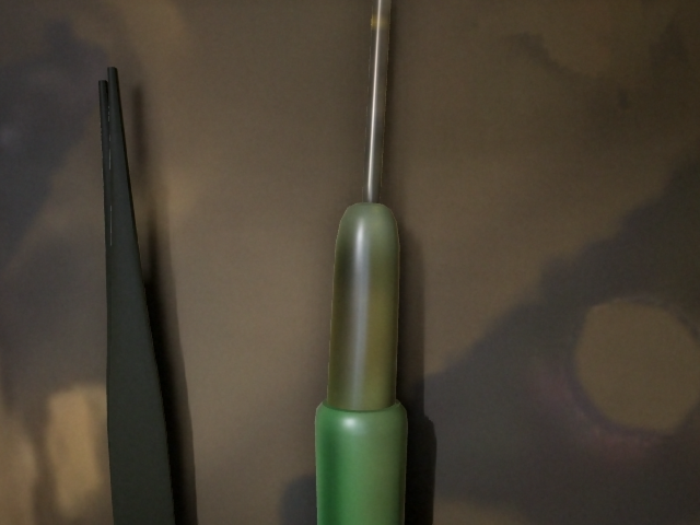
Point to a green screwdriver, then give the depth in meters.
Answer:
(368, 389), 0.072 meters

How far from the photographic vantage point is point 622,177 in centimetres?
8.1

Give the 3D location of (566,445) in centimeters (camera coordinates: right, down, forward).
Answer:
(3.2, 2.7, 8.2)

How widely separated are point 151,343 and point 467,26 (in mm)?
67

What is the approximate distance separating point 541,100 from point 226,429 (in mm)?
69

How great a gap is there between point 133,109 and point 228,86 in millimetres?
15

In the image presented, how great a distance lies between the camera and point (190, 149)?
3.35 inches

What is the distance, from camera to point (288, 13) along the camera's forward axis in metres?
0.084

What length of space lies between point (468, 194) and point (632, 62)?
0.031 metres

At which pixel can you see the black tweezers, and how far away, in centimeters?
(147, 485), 8.0 centimeters

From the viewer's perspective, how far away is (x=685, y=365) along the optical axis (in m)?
0.081

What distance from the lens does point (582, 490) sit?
8.1 centimetres

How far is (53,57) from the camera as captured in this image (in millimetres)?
86

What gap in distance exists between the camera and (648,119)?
0.265 ft

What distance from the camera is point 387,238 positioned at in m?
0.073

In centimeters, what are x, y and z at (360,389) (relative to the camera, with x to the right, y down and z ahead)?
(0.1, 1.7, 7.2)
